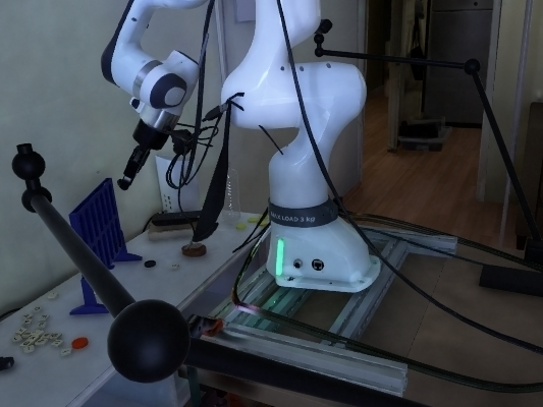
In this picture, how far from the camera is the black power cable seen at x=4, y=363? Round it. 99 cm
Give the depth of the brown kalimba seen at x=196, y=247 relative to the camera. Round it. 143 cm
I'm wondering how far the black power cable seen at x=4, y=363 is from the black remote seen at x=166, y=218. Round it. 66 cm
